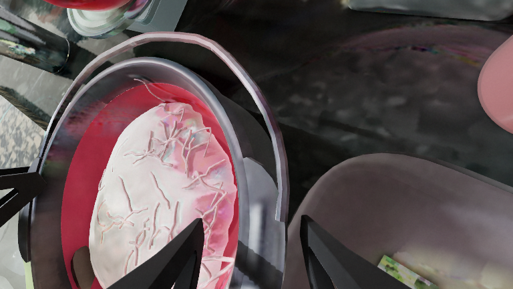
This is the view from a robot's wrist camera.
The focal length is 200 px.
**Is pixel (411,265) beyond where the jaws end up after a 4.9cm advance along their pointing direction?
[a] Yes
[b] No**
[a] Yes

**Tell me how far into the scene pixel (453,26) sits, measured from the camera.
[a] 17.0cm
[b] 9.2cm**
[a] 17.0cm

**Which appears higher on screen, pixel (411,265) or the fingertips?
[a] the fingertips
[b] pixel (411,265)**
[a] the fingertips

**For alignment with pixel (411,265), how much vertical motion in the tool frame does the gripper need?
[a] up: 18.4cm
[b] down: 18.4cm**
[b] down: 18.4cm

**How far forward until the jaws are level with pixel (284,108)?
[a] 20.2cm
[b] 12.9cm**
[b] 12.9cm

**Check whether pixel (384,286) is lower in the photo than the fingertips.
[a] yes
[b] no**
[a] yes

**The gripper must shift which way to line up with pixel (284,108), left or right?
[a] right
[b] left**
[a] right

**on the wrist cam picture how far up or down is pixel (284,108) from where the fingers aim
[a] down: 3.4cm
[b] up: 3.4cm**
[b] up: 3.4cm

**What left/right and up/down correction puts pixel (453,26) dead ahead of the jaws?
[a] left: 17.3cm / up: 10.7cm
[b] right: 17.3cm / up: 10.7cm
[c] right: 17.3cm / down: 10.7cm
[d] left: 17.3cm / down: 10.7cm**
[b] right: 17.3cm / up: 10.7cm

